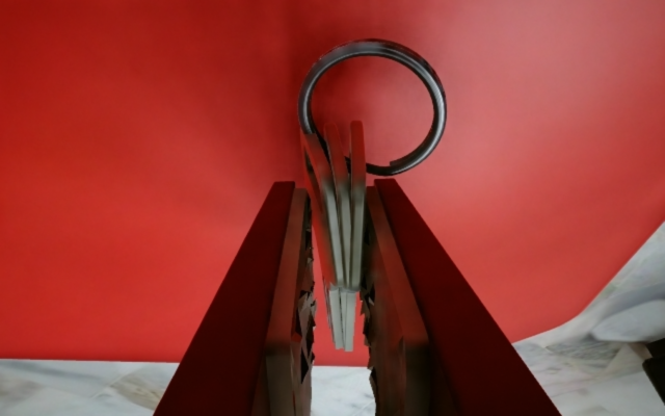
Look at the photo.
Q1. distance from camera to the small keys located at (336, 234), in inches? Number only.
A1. 2.2

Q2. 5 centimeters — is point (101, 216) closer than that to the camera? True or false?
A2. false

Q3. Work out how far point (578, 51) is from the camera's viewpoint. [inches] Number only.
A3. 2.7

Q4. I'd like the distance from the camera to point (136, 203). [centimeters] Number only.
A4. 8.7

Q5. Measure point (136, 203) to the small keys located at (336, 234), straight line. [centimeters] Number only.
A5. 5.2

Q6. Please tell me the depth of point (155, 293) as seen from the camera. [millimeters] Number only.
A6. 109

